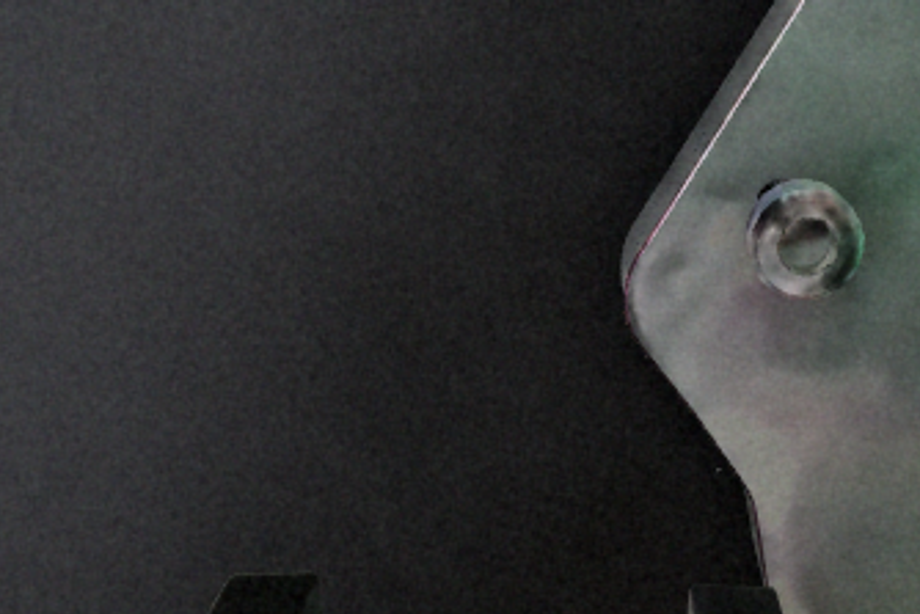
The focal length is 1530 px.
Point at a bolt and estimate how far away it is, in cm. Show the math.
Location: (811, 235)
Endpoints: (805, 179), (805, 300)
Size in pixels = 300 - 179 = 121 px
Physical size ≈ 1.3 cm
Depth = focal length · physical size / size in pixels = 1530 · 1.3 / 121 = 16.4 cm
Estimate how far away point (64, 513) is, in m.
0.233
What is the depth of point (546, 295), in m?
0.220
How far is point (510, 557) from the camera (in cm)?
23.5
